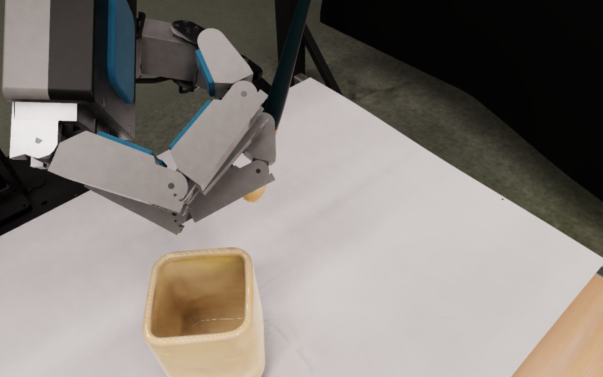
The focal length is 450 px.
**Give me the range from the camera to the beige square cup at (214,300). (Unit: centimetres) Round it. Answer in JSON.**
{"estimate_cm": 43}

**How much distance separates the camera from the makeup brush at (282,87)? (Unit: centimetres) Round it. Answer in JSON.**
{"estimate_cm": 29}

**camera to pixel (403,19) distance pls
(Unit: centimetres) Round it. Answer in JSON.**
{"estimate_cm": 155}

**Tell me the distance from the viewpoint to pixel (525,178). (Unit: centimetres) Round it. Answer in JSON.**
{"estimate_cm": 151}

